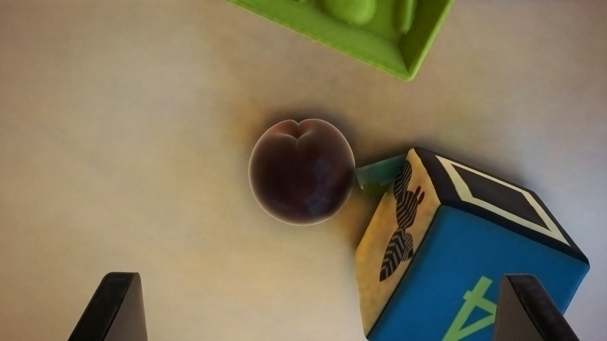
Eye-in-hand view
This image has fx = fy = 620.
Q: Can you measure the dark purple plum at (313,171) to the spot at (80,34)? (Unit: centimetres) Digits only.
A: 14.2
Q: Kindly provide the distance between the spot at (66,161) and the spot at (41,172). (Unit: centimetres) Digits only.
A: 1.6
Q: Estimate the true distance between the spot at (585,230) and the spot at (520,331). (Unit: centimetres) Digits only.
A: 27.4
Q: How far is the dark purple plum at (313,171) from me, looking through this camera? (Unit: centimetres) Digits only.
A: 29.3
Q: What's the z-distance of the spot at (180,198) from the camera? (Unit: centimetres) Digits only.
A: 35.6
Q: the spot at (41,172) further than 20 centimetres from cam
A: Yep
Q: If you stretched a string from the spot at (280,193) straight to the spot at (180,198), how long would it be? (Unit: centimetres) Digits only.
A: 8.4
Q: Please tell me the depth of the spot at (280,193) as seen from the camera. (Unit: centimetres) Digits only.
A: 29.6
